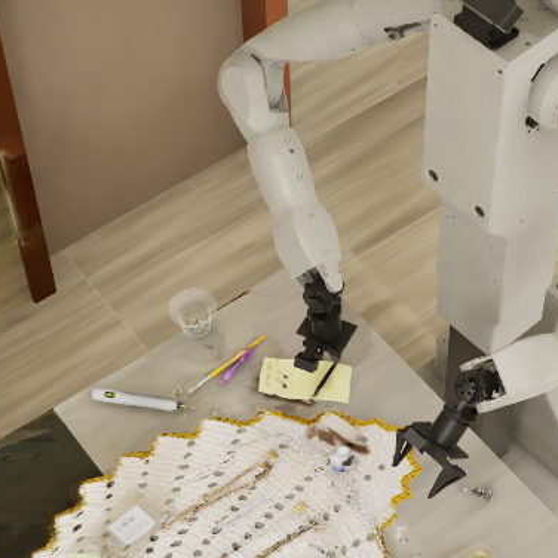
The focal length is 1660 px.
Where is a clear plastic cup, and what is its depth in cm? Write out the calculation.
Pixel: (184, 304)
Edge pixels: (178, 293), (210, 326)
Size in the image = √((210 − 178)² + (326 − 293)²) = 46 px
Actual size ≈ 9.6 cm
Distance = focal length × actual size / size in the image = 1660 × 9.6 / 46 = 346.4 cm
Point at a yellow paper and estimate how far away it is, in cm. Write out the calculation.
Pixel: (339, 388)
Edge pixels: (259, 376), (350, 382)
Size in the image = √((350 − 259)² + (382 − 376)²) = 91 px
Actual size ≈ 18.3 cm
Distance = focal length × actual size / size in the image = 1660 × 18.3 / 91 = 333.8 cm
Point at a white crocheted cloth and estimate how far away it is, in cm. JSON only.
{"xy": [319, 494], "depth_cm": 319.8}
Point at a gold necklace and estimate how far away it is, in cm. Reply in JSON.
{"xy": [263, 465], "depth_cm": 323.3}
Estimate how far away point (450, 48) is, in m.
2.80
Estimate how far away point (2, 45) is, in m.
3.83
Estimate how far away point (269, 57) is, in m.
3.16
